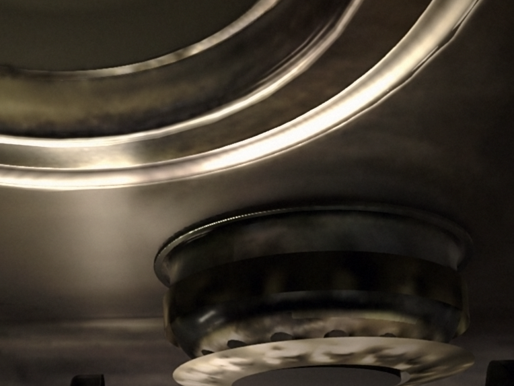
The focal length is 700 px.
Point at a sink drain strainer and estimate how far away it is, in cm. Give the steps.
Location: (240, 302)
Endpoints: (163, 304), (467, 294)
Size in pixels = √((467 − 163)² + (304 − 294)²) = 304 px
Actual size ≈ 7.0 cm
Distance = focal length × actual size ÷ size in pixels = 700 × 7.0 ÷ 304 = 16.1 cm
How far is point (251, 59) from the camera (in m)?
0.114
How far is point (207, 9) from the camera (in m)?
0.120
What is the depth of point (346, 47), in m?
0.102
